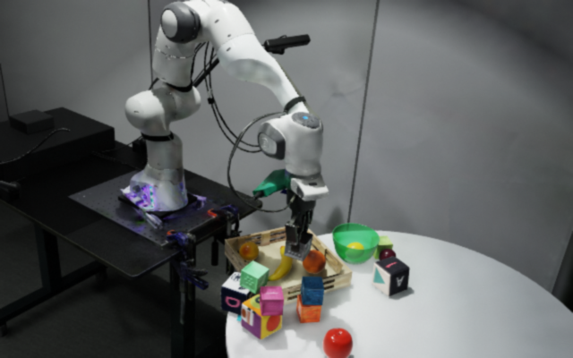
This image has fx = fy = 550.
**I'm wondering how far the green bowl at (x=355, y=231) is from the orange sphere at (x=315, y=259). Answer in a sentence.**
The straight-line distance between the orange sphere at (x=315, y=259) and the green bowl at (x=355, y=231) is 0.23 m.

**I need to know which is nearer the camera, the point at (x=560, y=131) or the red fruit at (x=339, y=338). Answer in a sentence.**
Measured from the camera, the closer of the point at (x=560, y=131) and the red fruit at (x=339, y=338) is the red fruit at (x=339, y=338).

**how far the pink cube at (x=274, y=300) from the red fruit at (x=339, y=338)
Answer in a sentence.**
The pink cube at (x=274, y=300) and the red fruit at (x=339, y=338) sit about 0.18 m from each other.

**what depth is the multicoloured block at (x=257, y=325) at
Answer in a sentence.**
Seen from the camera, the multicoloured block at (x=257, y=325) lies at a depth of 1.38 m.

